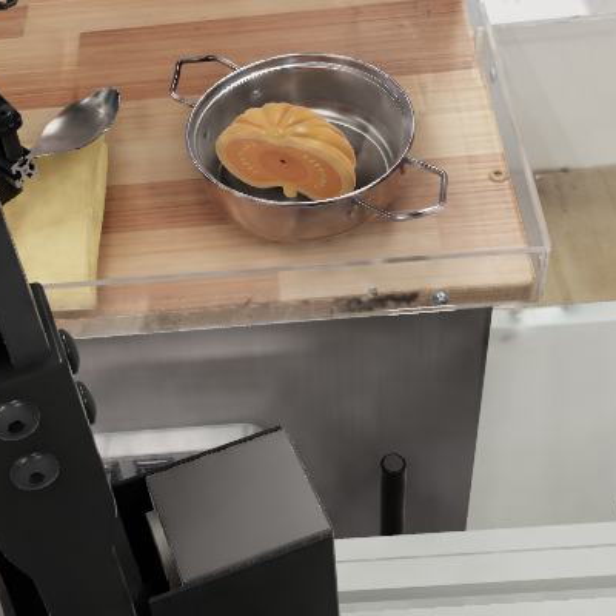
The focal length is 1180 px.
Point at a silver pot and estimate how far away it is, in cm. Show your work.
Location: (299, 217)
Opposite edges: (188, 150), (412, 143)
Size in pixels = √((412 - 188)² + (150 - 143)²) = 224 px
Real size ≈ 9.5 cm
Distance = focal length × real size / size in pixels = 1180 × 9.5 / 224 = 50.0 cm
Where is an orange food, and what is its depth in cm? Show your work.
Location: (302, 153)
Opposite edges: (225, 130), (354, 169)
Size in pixels = √((354 - 225)² + (169 - 130)²) = 135 px
Real size ≈ 5.6 cm
Distance = focal length × real size / size in pixels = 1180 × 5.6 / 135 = 48.9 cm
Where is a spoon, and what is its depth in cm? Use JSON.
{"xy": [65, 131], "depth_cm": 53.3}
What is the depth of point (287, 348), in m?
0.540
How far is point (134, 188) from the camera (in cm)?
53.7
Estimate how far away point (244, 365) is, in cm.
55.0
